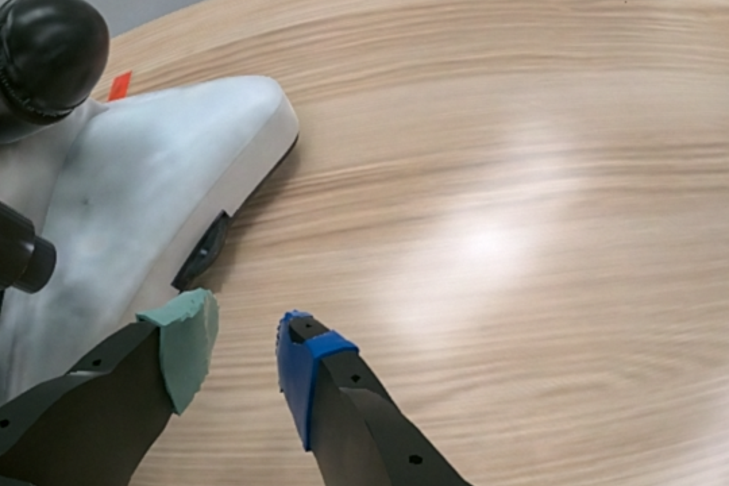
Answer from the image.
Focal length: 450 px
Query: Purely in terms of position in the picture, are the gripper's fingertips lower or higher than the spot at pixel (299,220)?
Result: lower
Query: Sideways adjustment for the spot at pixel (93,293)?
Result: left by 73 mm
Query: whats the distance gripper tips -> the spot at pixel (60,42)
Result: approx. 103 mm
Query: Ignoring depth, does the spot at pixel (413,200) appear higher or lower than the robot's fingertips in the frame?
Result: higher
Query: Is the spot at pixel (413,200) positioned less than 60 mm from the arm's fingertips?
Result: no
